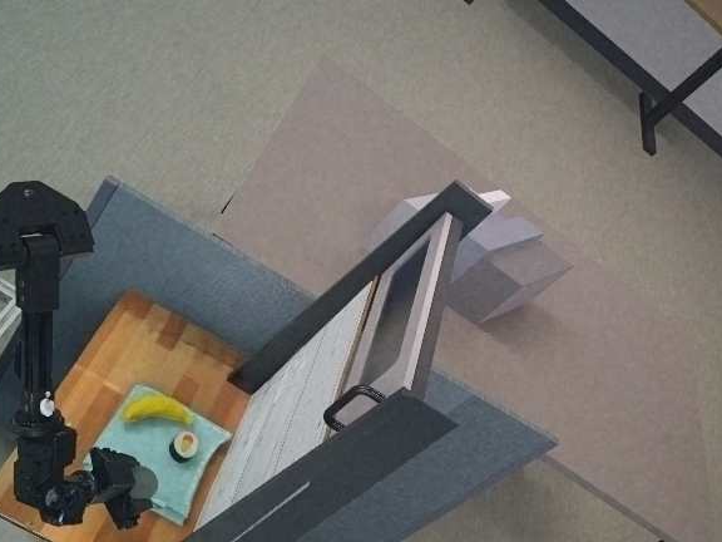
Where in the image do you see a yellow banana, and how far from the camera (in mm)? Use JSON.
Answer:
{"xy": [148, 404], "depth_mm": 1118}

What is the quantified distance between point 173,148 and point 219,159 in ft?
0.462

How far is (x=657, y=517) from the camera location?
1.649 meters

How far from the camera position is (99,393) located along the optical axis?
1.131m

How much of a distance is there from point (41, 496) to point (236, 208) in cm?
73.4

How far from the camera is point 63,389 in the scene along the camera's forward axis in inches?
43.50

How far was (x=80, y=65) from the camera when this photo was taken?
2.259 meters

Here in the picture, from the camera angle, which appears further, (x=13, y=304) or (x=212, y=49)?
(x=212, y=49)

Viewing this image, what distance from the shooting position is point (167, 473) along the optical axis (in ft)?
3.632

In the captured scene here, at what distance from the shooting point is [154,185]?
216.1 centimetres

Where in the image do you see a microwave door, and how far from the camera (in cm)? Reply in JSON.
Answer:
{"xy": [399, 310], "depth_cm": 91.1}

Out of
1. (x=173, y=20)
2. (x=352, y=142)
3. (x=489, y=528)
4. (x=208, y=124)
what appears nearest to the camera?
(x=352, y=142)

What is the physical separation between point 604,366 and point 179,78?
149.2 centimetres

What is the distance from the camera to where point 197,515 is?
110.9 centimetres

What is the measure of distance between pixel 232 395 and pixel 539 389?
70.4 cm

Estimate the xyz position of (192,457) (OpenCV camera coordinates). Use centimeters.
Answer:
(-23.3, 25.7, 114.1)

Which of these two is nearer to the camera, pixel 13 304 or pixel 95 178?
pixel 13 304

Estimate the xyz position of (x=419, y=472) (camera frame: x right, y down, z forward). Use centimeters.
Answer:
(10.5, 36.2, 146.4)

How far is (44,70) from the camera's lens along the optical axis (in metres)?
2.171
